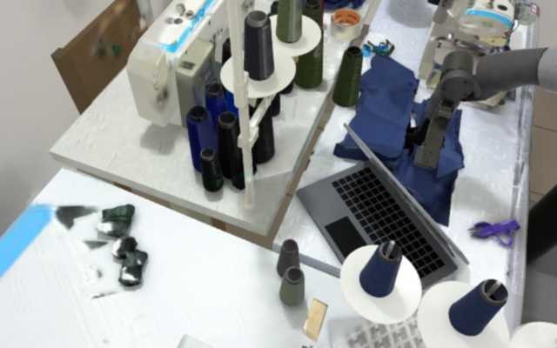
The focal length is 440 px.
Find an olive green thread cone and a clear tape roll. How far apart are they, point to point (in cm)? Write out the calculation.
Olive green thread cone: pixel (351, 87), depth ≈ 110.6 cm
Clear tape roll: pixel (337, 18), depth ≈ 130.1 cm
Offset across the image ≈ 24.4 cm
Depth offset = 130.1 − 110.6 = 19.5 cm
Distance = √(offset across the image² + depth offset²) = √(24.4² + 19.5²) = 31.2 cm
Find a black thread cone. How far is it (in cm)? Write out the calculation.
Pixel: (256, 20)
Edges: (258, 10), (258, 80)
Apparent span = 80 − 10 = 70 px
True span ≈ 11.5 cm
Depth = focal length × true span ÷ apparent span = 440 × 11.5 ÷ 70 = 72.3 cm
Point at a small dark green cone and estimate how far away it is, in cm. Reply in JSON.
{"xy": [211, 179], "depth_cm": 91.9}
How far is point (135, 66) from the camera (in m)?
0.893
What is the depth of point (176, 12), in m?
0.976
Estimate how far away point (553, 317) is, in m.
1.368
